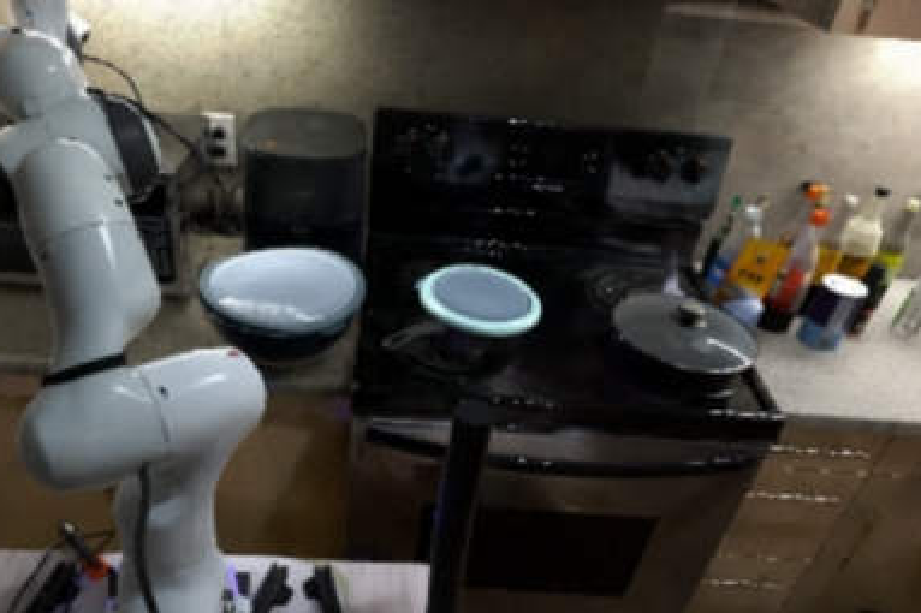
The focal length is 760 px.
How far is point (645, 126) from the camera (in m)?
1.696
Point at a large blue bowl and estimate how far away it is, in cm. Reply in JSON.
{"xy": [289, 347], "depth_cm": 131.2}
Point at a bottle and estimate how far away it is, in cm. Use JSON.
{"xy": [799, 260], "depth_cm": 156.3}
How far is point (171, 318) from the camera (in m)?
1.522
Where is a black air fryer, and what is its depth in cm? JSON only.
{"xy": [328, 157], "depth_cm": 147.6}
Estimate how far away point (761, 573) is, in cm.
177.9
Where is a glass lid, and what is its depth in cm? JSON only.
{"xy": [645, 328], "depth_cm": 136.0}
